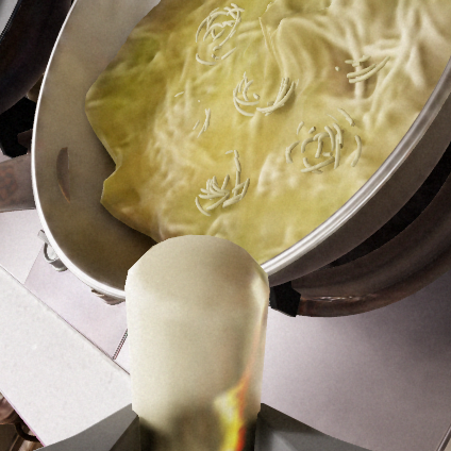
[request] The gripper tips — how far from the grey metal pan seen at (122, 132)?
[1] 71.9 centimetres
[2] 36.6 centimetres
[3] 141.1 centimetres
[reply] 2
